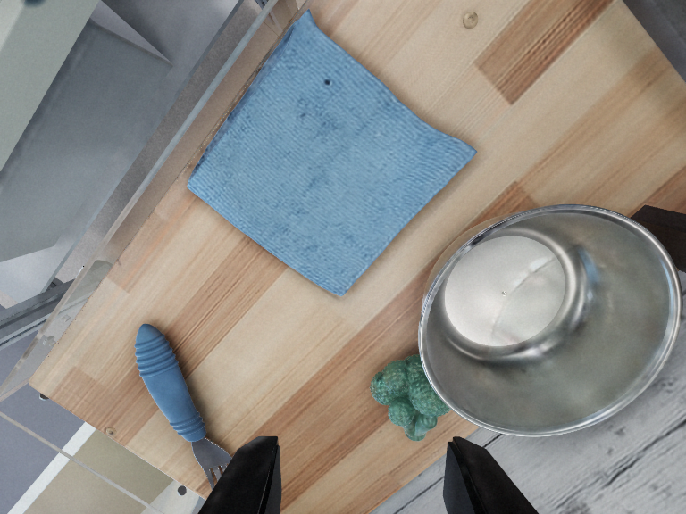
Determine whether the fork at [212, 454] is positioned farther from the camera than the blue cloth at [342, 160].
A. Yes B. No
A
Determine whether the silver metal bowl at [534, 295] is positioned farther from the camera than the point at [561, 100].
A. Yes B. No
A
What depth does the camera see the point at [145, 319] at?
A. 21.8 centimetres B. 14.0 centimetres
A
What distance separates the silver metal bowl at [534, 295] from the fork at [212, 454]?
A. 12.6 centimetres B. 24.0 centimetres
B
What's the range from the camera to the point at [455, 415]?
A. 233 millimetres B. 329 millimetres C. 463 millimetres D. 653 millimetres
A
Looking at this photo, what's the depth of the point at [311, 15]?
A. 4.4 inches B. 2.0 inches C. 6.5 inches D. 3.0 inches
C
